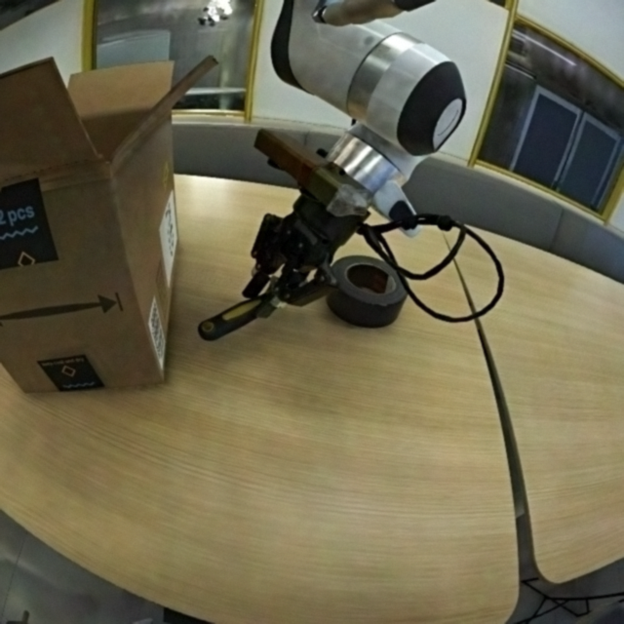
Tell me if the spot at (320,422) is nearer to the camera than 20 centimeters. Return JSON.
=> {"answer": false}
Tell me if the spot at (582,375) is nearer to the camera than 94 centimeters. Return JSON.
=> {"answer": true}
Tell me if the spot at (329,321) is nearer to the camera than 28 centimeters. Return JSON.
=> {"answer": false}
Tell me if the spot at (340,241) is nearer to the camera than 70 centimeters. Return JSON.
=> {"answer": true}
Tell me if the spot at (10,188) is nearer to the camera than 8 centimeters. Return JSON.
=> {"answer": false}
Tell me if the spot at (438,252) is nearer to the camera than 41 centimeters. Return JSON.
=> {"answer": false}
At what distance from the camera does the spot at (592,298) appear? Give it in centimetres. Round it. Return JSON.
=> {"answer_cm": 70}
